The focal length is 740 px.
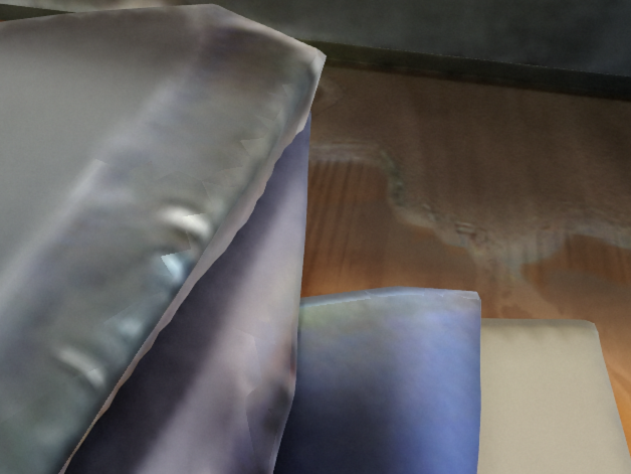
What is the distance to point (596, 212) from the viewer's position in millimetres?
308

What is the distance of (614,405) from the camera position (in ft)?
0.626

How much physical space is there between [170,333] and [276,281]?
24 mm

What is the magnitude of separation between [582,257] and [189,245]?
0.748ft

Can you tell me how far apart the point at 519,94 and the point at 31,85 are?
0.299 m

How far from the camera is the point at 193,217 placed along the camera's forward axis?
99 millimetres

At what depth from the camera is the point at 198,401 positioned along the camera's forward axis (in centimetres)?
11.6

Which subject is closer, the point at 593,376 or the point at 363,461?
the point at 363,461

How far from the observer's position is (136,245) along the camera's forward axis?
0.091 metres

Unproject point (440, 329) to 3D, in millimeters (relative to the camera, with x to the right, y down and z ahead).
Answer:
(27, 20, 163)

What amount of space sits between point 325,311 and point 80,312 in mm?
83

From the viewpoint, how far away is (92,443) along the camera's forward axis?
0.104 metres

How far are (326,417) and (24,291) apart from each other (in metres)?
0.069

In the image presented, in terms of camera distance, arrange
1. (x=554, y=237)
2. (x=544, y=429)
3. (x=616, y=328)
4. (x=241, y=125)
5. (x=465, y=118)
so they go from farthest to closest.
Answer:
(x=465, y=118) → (x=554, y=237) → (x=616, y=328) → (x=544, y=429) → (x=241, y=125)

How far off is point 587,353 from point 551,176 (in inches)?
5.51

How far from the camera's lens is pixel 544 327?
0.206m

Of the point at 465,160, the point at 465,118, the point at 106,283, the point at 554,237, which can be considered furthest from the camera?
the point at 465,118

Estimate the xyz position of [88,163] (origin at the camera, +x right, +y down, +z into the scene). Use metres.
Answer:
(-0.032, -0.010, 0.102)

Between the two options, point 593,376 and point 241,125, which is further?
point 593,376

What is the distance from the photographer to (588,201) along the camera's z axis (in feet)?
1.028

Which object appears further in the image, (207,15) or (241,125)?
(207,15)

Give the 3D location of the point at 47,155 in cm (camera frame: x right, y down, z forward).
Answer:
(-3.7, -1.1, 10.2)

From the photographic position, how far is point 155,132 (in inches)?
4.42
